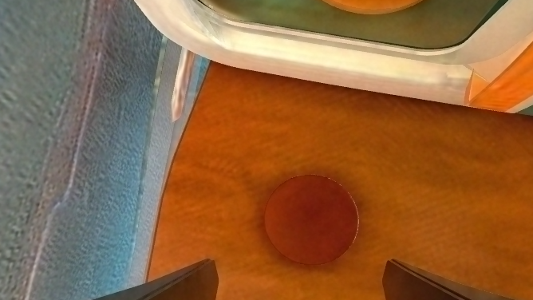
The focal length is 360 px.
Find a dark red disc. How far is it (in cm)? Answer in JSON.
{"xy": [321, 205], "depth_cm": 16.0}
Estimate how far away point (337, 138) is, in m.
0.18
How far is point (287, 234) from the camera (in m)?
0.16
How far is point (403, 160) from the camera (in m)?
0.18
